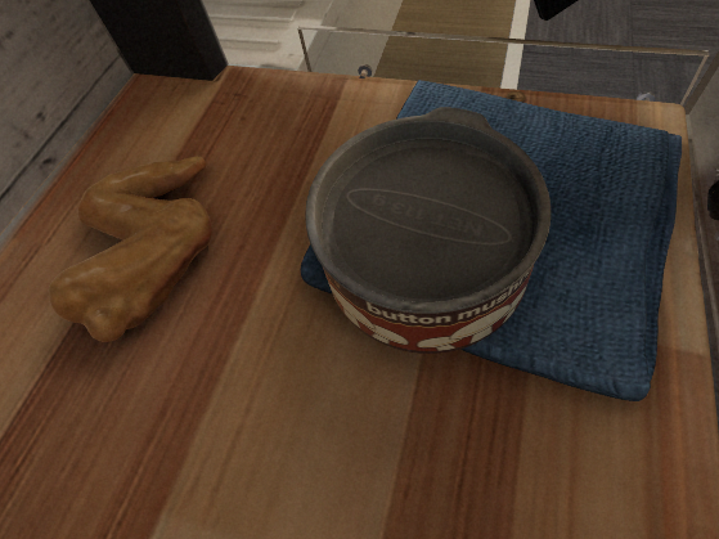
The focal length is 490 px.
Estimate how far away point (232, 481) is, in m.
0.137
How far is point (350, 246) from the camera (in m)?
0.139
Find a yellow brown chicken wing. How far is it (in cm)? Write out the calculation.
Position in the image: (175, 237)
Endpoints: (68, 321), (192, 157)
Size in the image = sqrt((192 - 68)^2 + (321 - 157)^2) = 206 px
Actual size: about 7.2 cm
Depth = focal length * actual size / size in the image = 490 * 7.2 / 206 = 17.1 cm
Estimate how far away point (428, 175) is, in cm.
15.0
